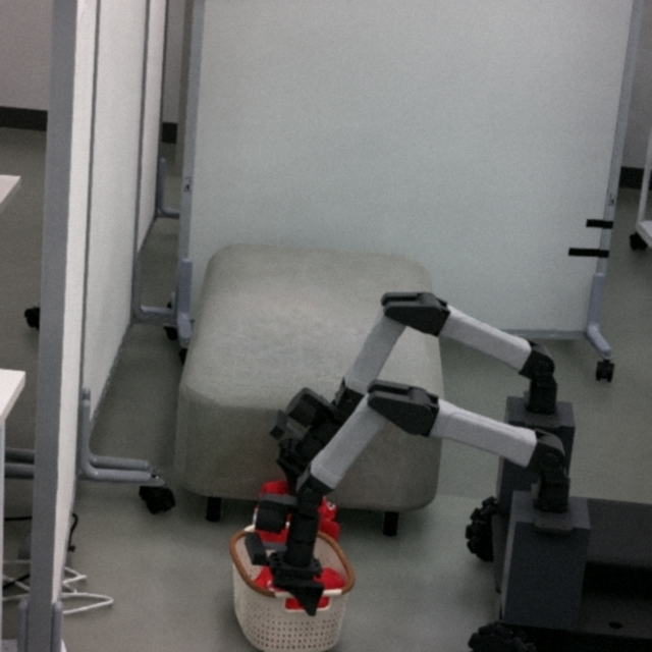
(1) Depth of the surface at 323,378 from the viewer, in m?
Solution: I'd say 4.42m.
(2) From this vantage point, how far off is the surface at 518,192, in m?
Solution: Looks like 5.56m.
(3) Estimate the camera's range to the surface at 245,227. (Unit: m)
Solution: It's about 5.47m away.
(4) Compute the depth of the surface at 510,385 in camera coordinates. (Unit: m)
Solution: The camera is 5.48m from the surface at 510,385.
(5) i need the depth for the surface at 523,140
(Unit: m)
Solution: Around 5.51m.
